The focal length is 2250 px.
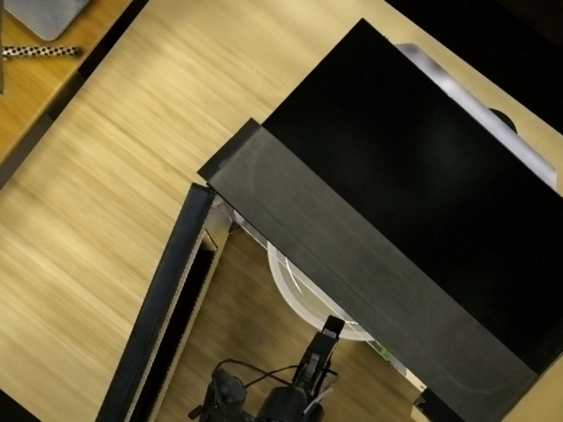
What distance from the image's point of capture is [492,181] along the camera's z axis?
2590 millimetres

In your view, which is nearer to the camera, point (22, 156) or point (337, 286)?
point (337, 286)

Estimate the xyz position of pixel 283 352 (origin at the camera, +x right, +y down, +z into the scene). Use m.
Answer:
(0.003, 0.179, 2.833)

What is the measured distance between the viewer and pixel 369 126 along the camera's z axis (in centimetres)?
260.6

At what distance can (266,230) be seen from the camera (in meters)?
2.595

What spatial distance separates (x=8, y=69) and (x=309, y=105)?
43.4cm

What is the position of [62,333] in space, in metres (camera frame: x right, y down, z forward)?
(-0.276, 0.155, 2.851)

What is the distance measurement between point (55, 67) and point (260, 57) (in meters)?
0.265

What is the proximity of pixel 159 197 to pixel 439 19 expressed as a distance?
33.89 inches

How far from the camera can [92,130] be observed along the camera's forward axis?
2888mm

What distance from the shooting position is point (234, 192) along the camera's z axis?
2.603 metres

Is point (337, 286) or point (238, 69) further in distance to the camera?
point (238, 69)

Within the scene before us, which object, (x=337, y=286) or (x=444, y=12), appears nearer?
(x=337, y=286)

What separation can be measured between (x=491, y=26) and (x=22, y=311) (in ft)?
3.467

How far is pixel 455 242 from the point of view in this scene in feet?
8.472

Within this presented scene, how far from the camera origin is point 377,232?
258.8cm

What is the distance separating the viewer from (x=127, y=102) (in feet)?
9.485
